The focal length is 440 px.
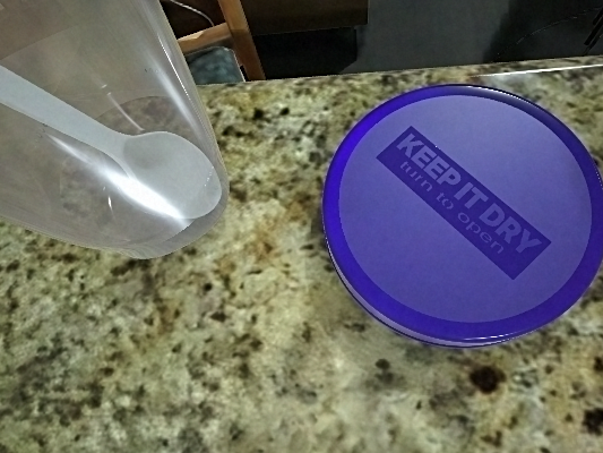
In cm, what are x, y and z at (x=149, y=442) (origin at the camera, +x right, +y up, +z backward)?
(-6.5, -9.3, -19.0)

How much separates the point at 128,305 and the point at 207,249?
0.045 metres

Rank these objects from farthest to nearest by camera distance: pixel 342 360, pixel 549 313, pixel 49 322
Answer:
pixel 49 322
pixel 342 360
pixel 549 313

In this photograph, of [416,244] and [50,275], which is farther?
[50,275]

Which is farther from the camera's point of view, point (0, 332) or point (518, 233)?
point (0, 332)

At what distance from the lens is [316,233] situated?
209mm

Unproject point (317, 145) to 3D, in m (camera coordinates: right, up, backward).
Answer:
(0.008, 0.041, -0.224)

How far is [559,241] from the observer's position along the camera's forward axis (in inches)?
6.71

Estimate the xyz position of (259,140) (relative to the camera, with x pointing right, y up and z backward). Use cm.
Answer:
(-2.2, 4.4, -22.9)

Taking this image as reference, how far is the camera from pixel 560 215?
0.173 m

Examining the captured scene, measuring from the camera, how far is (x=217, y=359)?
0.197 meters

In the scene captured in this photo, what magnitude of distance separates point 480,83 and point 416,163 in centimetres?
7.0

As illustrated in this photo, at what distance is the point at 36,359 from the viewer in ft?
0.683

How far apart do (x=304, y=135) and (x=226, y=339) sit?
10.7 centimetres

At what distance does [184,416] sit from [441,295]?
0.120 meters

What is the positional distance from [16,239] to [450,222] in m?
0.215

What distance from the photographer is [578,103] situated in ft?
0.697

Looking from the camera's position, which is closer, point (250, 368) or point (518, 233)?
point (518, 233)

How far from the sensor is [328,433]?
0.598ft

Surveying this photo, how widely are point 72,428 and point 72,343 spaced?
3.7 centimetres

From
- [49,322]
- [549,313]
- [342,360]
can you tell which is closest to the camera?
[549,313]

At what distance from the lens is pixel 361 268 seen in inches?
6.97

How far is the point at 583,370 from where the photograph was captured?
177mm
